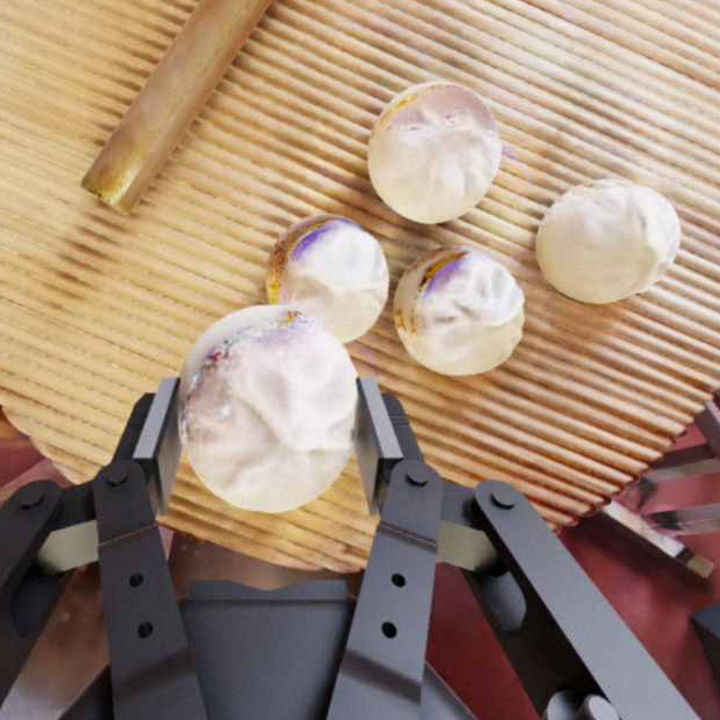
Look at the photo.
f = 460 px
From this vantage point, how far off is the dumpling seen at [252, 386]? That's 12.7 centimetres.
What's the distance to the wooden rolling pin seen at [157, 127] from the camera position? I'd say 18.4 centimetres.
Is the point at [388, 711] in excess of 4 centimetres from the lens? yes
